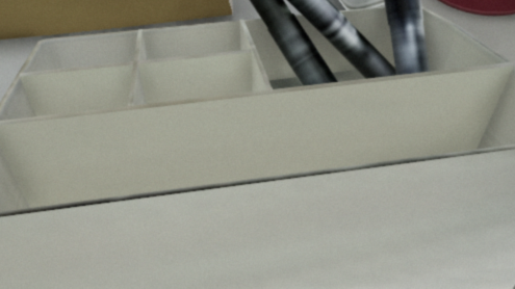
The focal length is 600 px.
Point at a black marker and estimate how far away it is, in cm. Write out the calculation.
Location: (405, 23)
Edge pixels: (385, 5), (421, 0)
Apparent span = √((421 − 385)² + (5 − 0)²) = 36 px
Actual span ≈ 2.0 cm
Distance = focal length × actual span ÷ apparent span = 600 × 2.0 ÷ 36 = 33.3 cm
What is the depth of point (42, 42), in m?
0.345
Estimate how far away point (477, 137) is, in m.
0.290
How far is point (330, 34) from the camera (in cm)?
34.1
